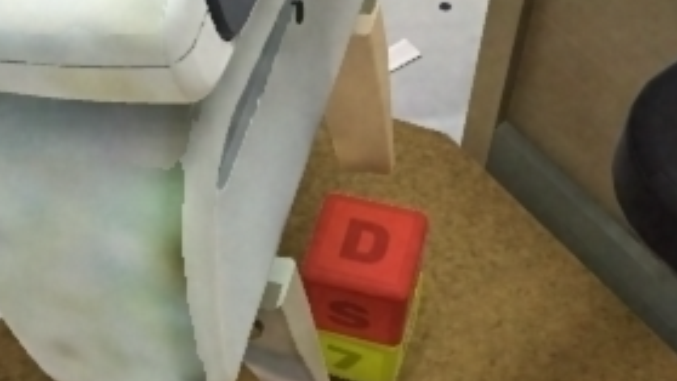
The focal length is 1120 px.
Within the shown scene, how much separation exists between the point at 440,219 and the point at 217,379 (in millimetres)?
237

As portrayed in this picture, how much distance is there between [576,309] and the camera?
1.357 feet

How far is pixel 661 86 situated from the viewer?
27.1 centimetres

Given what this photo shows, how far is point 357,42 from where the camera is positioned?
32.7cm

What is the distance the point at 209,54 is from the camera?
15.8 centimetres

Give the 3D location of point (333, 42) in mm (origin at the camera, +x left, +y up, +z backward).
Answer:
(1, 34, -263)

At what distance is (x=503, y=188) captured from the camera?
17.53 inches

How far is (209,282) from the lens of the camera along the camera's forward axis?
0.190 m

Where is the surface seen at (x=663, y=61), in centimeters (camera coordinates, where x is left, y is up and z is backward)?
(-10.3, 4.1, -36.2)

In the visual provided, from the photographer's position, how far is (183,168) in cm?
17.2

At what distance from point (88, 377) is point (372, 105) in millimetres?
159

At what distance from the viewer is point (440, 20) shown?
0.779m

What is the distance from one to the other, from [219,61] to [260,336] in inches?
5.03
